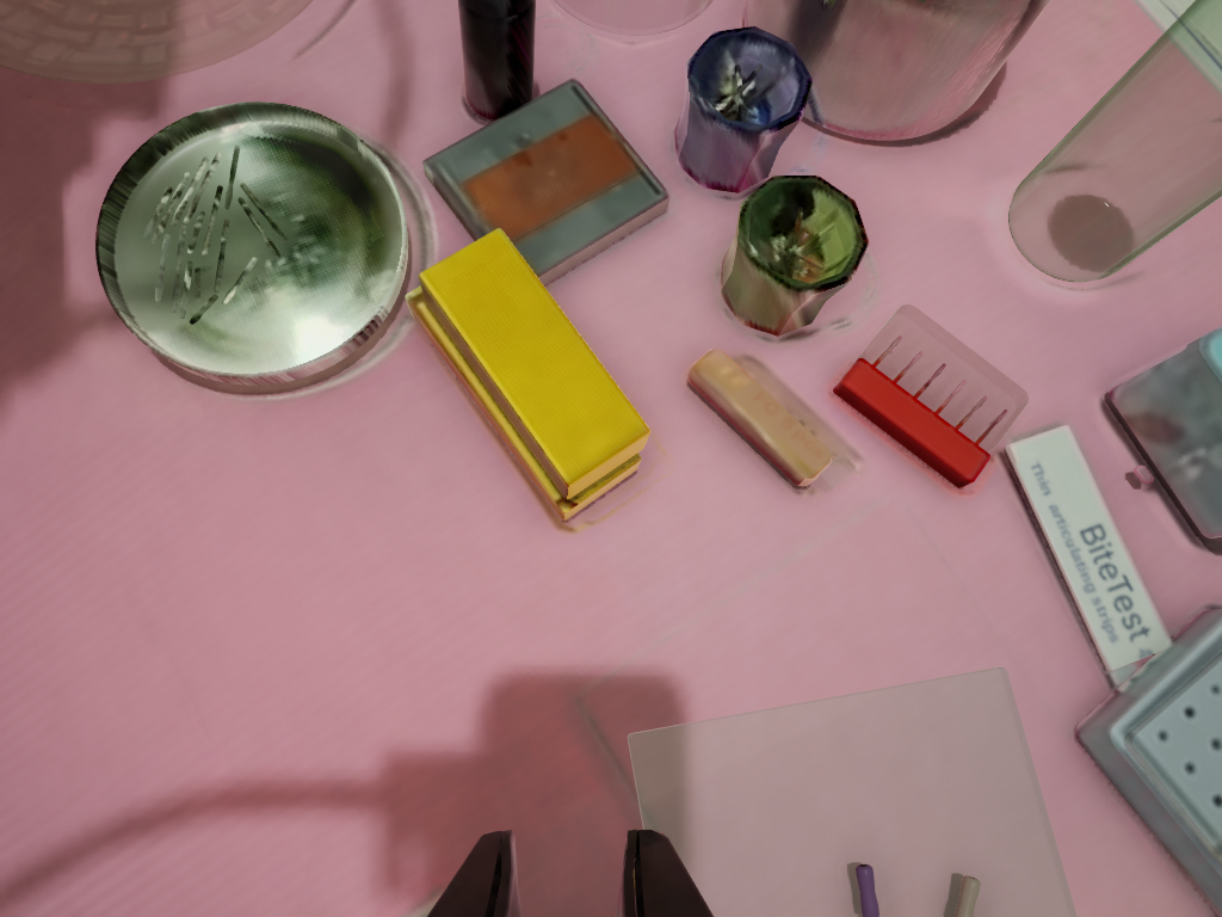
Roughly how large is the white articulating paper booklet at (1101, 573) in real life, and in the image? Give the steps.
Actual span ~ 5.9 cm
Opposite edges: (1037, 434), (1141, 659)
Apparent span = sqrt((1141 - 1037)**2 + (659 - 434)**2) = 248 px
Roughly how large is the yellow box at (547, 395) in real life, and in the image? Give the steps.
Actual span ~ 6.5 cm
Opposite edges: (446, 258), (614, 485)
Apparent span = sqrt((614 - 446)**2 + (485 - 258)**2) = 282 px
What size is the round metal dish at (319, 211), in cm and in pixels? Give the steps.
Actual span ~ 7.3 cm
Opposite edges: (95, 243), (407, 243)
Apparent span = 407 - 95 = 312 px
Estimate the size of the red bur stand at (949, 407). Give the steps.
Actual span ~ 4.0 cm
Opposite edges: (868, 345), (997, 443)
Apparent span = sqrt((997 - 868)**2 + (443 - 345)**2) = 162 px
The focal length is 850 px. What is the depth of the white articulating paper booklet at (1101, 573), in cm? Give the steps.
Depth = focal length * actual span / apparent span = 850 * 5.9 / 248 = 20.2 cm
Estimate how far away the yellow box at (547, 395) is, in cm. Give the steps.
Depth = focal length * actual span / apparent span = 850 * 6.5 / 282 = 19.6 cm
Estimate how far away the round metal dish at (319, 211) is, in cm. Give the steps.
Depth = focal length * actual span / apparent span = 850 * 7.3 / 312 = 19.9 cm
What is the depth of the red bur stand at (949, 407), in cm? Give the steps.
Depth = focal length * actual span / apparent span = 850 * 4.0 / 162 = 21.0 cm
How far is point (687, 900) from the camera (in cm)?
7.5
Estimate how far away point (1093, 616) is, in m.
0.207
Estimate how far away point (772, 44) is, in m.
0.212
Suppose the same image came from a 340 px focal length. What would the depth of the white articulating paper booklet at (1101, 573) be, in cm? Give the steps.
Depth = focal length * actual span / apparent span = 340 * 5.9 / 248 = 8.1 cm
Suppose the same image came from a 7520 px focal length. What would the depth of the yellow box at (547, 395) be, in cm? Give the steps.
Depth = focal length * actual span / apparent span = 7520 * 6.5 / 282 = 173.3 cm
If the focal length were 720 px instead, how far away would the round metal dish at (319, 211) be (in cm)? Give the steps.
Depth = focal length * actual span / apparent span = 720 * 7.3 / 312 = 16.8 cm
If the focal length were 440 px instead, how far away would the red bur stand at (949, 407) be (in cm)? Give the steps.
Depth = focal length * actual span / apparent span = 440 * 4.0 / 162 = 10.9 cm
